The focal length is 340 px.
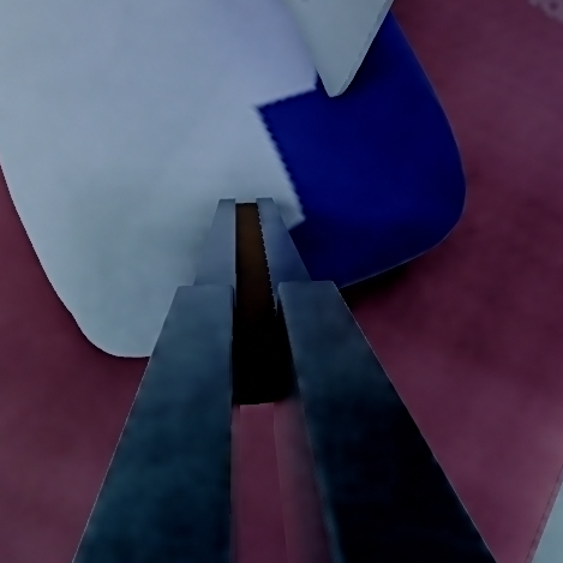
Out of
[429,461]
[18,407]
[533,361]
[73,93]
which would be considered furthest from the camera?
[533,361]

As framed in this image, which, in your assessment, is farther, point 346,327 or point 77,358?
point 77,358

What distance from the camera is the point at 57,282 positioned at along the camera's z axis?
0.082m

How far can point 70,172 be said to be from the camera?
0.250 feet

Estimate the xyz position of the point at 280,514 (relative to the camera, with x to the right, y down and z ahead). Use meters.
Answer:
(-0.001, 0.076, 0.106)

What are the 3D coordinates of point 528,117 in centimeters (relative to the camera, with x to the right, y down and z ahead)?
(9.2, -6.2, 13.7)

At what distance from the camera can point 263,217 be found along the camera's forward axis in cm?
6.8

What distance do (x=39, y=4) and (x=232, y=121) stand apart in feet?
0.191

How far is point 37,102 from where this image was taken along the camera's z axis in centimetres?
7.8

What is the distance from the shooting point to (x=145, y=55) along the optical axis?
80mm

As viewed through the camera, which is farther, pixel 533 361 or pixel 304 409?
pixel 533 361

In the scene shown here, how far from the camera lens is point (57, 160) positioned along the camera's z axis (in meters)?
0.077

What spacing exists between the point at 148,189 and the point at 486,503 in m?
0.143

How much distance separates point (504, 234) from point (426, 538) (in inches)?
5.41

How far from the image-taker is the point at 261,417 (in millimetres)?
110

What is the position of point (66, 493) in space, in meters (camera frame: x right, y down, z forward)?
(-0.069, 0.068, 0.099)

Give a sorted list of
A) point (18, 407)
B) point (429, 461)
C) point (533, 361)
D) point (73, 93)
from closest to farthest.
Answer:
point (429, 461) → point (73, 93) → point (18, 407) → point (533, 361)

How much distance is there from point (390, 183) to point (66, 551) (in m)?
0.145

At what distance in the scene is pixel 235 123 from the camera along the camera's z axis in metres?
0.080

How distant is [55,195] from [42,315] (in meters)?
0.051

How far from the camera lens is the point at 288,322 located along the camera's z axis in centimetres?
3.1

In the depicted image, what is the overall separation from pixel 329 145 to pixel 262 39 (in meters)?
0.030

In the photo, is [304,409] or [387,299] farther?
[387,299]
